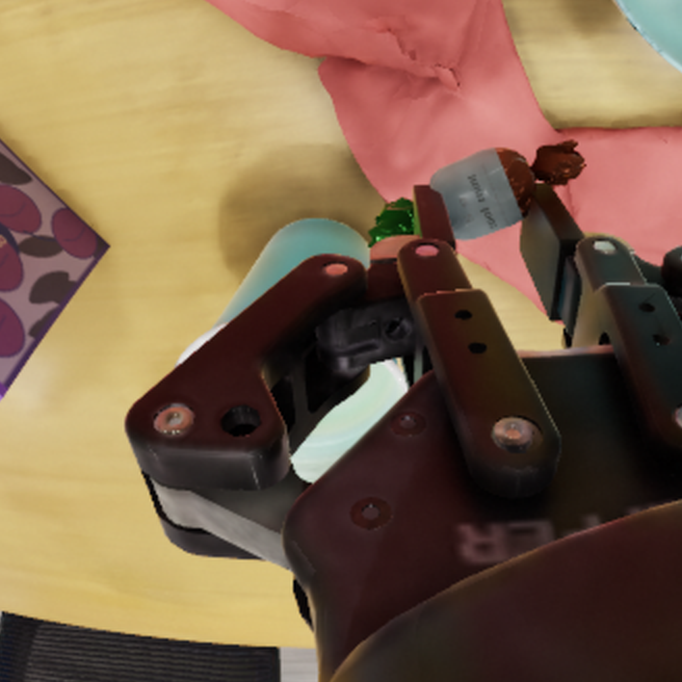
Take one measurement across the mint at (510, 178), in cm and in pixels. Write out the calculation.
True size ≈ 2.0 cm
Edge pixels: (496, 147), (527, 215)
Apparent size = √((527 − 496)² + (215 − 147)²) = 75 px
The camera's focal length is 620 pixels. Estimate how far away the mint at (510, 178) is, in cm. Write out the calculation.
Distance from the camera = focal length × true size ÷ apparent size = 620 × 2.0 ÷ 75 = 16.5 cm
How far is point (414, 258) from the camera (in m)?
0.122
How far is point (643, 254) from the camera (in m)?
0.316
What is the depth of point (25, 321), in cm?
24.9
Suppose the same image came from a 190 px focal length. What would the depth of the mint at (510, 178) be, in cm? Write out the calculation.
Distance from the camera = focal length × true size ÷ apparent size = 190 × 2.0 ÷ 75 = 5.1 cm
